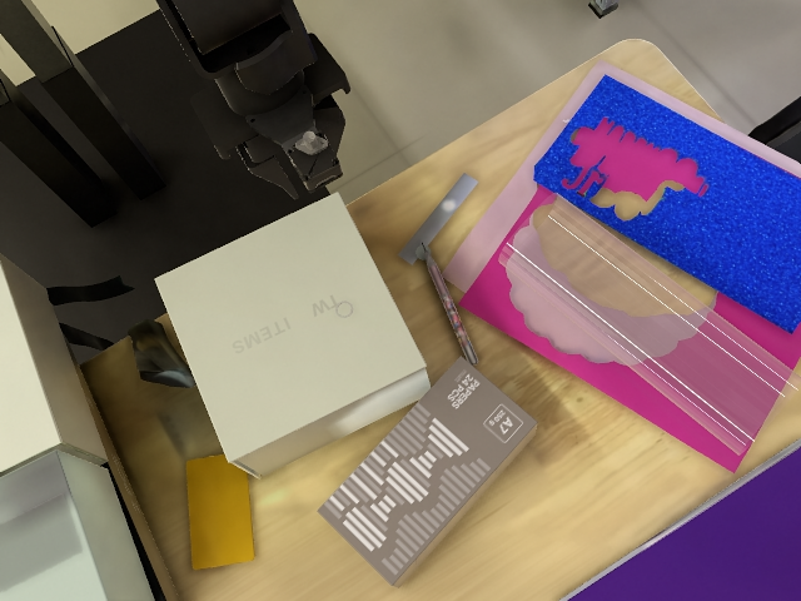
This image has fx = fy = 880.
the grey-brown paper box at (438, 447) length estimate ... 0.189 meters
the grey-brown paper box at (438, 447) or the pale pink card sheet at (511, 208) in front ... the grey-brown paper box
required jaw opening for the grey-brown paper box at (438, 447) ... 0.098 meters
